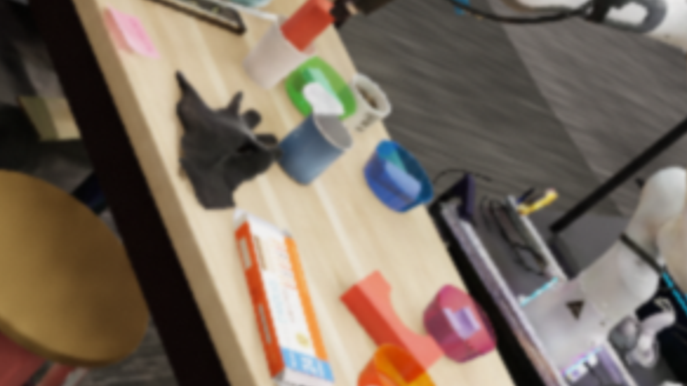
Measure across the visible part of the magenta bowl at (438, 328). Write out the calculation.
Actual span ≈ 10.7 cm
Edges: (434, 296), (481, 355)
Apparent span = √((481 - 434)² + (355 - 296)²) = 75 px
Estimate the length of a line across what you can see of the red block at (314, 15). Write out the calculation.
Actual span ≈ 8.3 cm
Edges: (288, 42), (329, 1)
Apparent span = √((329 - 288)² + (42 - 1)²) = 58 px
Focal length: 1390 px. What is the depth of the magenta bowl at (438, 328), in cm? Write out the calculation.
Depth = focal length · actual span / apparent span = 1390 · 10.7 / 75 = 198.3 cm
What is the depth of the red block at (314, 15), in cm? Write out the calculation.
Depth = focal length · actual span / apparent span = 1390 · 8.3 / 58 = 198.9 cm
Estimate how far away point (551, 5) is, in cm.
188.7
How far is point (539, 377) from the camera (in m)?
2.425
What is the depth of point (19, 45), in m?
2.964
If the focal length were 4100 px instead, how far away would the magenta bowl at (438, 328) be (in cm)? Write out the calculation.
Depth = focal length · actual span / apparent span = 4100 · 10.7 / 75 = 584.9 cm
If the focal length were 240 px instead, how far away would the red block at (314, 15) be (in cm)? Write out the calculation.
Depth = focal length · actual span / apparent span = 240 · 8.3 / 58 = 34.3 cm
